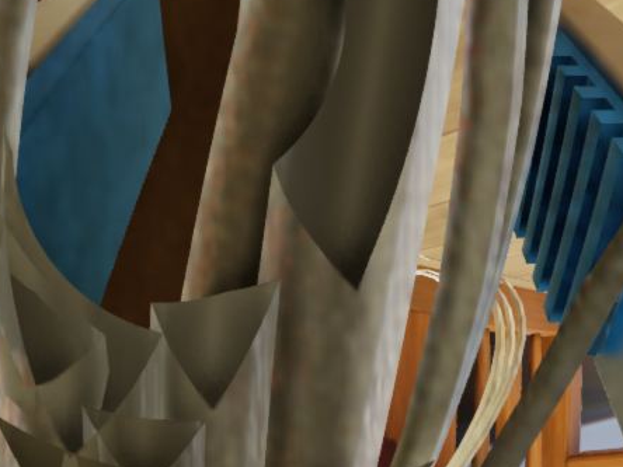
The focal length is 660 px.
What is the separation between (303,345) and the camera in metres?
0.02

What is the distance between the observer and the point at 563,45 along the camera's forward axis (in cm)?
5.4

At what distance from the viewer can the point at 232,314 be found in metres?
0.02

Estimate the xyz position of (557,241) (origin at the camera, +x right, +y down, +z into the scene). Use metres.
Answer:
(0.021, 0.001, 0.055)

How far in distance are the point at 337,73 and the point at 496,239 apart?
27 mm

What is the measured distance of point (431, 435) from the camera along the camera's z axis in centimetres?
4.6

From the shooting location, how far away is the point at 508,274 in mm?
835

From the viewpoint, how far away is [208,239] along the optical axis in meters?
0.02

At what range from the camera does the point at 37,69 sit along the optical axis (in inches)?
1.95

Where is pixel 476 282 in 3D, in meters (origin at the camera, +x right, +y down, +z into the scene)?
(0.010, 0.003, 0.041)

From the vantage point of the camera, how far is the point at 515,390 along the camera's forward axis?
0.90 m

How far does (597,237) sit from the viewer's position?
4.5cm

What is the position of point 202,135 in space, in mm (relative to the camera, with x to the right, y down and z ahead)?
(-24, -21, 142)
